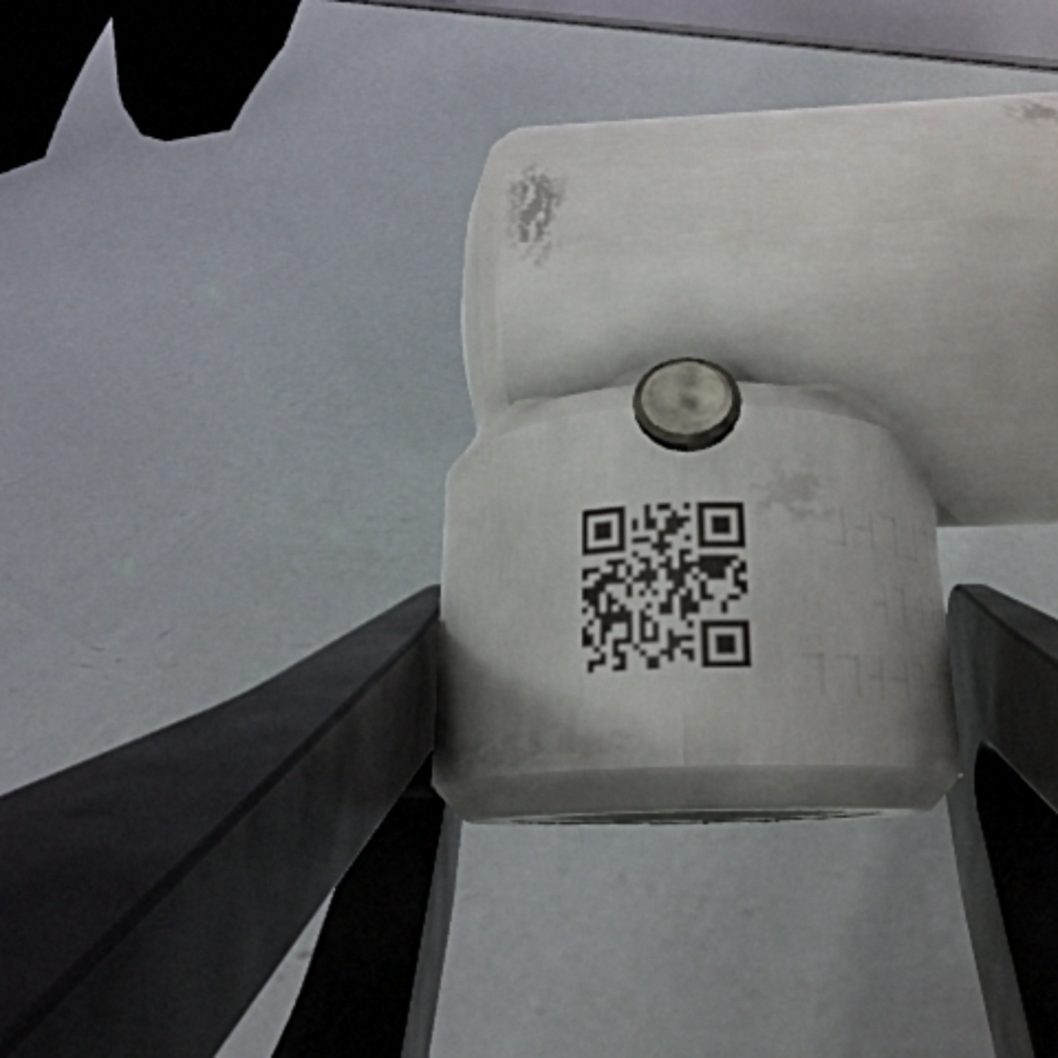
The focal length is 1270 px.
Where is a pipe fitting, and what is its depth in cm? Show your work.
Pixel: (761, 300)
Edge pixels: (774, 110), (774, 822)
Size in the image = 822 - 110 = 712 px
Actual size: about 5.1 cm
Depth = focal length * actual size / size in the image = 1270 * 5.1 / 712 = 9.1 cm
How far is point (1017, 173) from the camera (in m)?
0.089
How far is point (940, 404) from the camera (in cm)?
8.9
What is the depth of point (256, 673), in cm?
25.6
